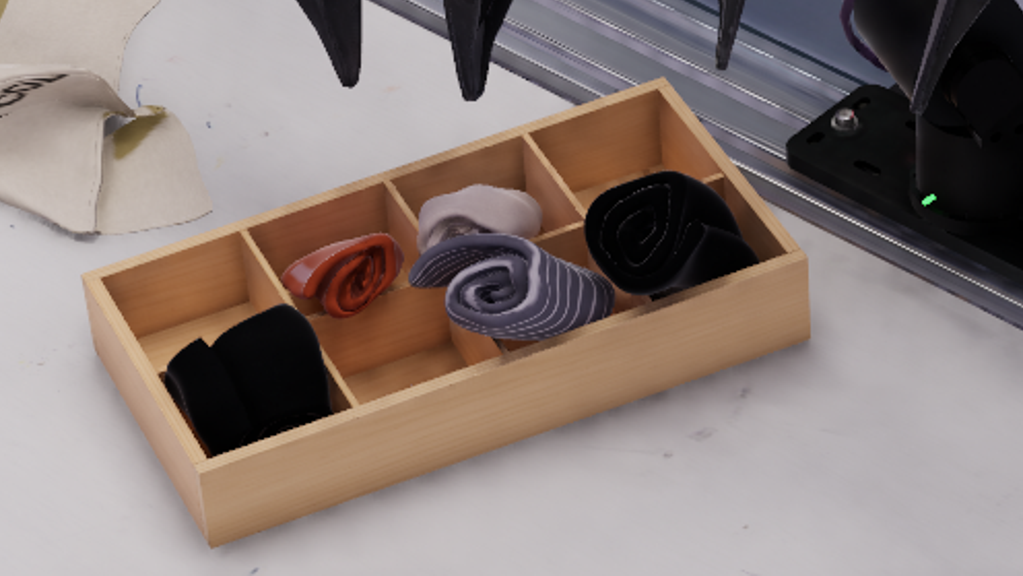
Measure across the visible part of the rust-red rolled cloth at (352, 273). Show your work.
Actual span ≈ 5.3 cm
Edges: (302, 299), (401, 249)
Span in the image = √((401 − 302)² + (299 − 249)²) = 111 px
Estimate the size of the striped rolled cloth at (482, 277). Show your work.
Actual span ≈ 8.2 cm
Edges: (426, 251), (584, 326)
Span in the image = √((584 − 426)² + (326 − 251)²) = 175 px
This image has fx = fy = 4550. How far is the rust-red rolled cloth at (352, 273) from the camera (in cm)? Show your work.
Depth = focal length × actual span / span in the image = 4550 × 5.3 / 111 = 217.3 cm
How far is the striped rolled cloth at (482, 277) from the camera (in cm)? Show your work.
Depth = focal length × actual span / span in the image = 4550 × 8.2 / 175 = 213.2 cm
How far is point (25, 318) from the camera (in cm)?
220.8
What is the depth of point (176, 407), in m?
2.08
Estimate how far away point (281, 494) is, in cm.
207.2
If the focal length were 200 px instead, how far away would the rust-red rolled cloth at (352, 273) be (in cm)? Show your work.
Depth = focal length × actual span / span in the image = 200 × 5.3 / 111 = 9.5 cm
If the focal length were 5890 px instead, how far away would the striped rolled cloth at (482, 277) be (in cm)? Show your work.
Depth = focal length × actual span / span in the image = 5890 × 8.2 / 175 = 276.0 cm
